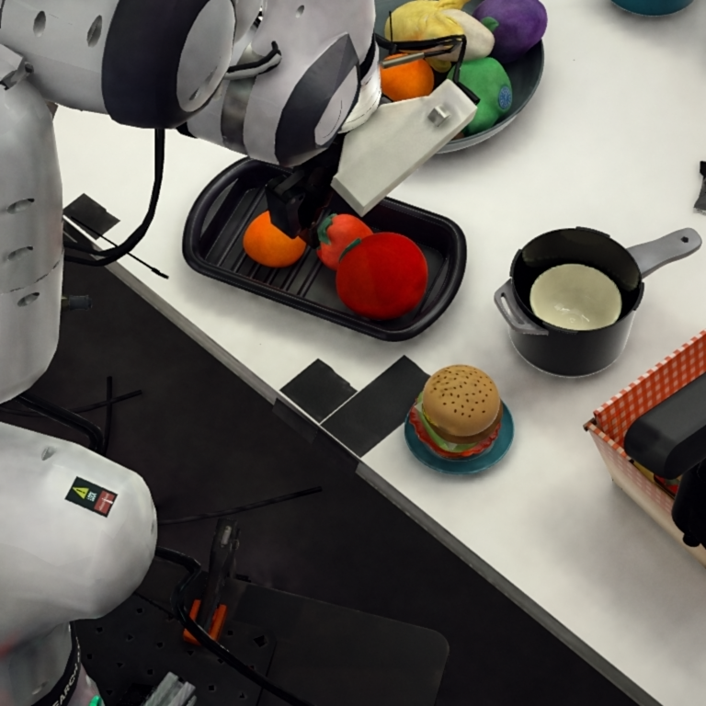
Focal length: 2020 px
80 cm — is the black saucepan seen at column 526, row 329 closer than that to the camera?
(A) No
(B) Yes
Answer:
A
Which one's nearer, the point at column 699, row 688 or the point at column 41, row 256?
(A) the point at column 699, row 688
(B) the point at column 41, row 256
Answer:
B
Can you measure the black saucepan seen at column 526, row 329 to the large red plush tomato seen at column 384, row 290?
(A) 6 cm
(B) 13 cm
Answer:
B
